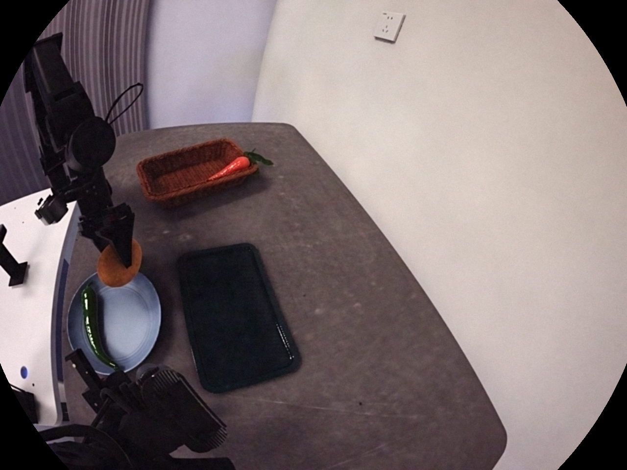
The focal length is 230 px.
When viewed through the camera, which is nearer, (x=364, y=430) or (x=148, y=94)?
(x=364, y=430)

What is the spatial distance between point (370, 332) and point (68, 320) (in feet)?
1.833

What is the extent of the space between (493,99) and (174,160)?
751 millimetres

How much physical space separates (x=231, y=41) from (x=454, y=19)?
1337 mm

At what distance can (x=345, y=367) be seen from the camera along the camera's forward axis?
0.351 m

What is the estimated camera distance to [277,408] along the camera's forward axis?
28.0 centimetres

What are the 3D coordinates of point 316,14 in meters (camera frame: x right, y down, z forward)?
(0.011, -0.901, 0.654)

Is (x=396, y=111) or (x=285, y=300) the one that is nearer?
(x=285, y=300)

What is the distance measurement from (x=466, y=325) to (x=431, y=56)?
601mm

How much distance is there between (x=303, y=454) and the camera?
235 mm

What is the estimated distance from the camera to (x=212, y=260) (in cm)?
42.2

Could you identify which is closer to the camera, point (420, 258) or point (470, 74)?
point (470, 74)

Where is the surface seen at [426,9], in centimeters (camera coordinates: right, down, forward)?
(26.2, -52.4, 31.3)

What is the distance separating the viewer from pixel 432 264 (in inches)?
19.22

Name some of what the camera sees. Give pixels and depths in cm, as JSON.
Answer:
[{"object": "red carrot", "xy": [244, 161], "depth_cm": 54.2}, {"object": "green chili pepper", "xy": [90, 295], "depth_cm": 25.9}, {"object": "brown wicker basket", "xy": [181, 192], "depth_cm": 43.9}, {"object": "dark teal tray", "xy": [235, 328], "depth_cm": 34.9}]

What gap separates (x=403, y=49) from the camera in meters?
0.415

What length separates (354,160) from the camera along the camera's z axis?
2.202ft

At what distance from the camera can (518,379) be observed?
0.929 feet
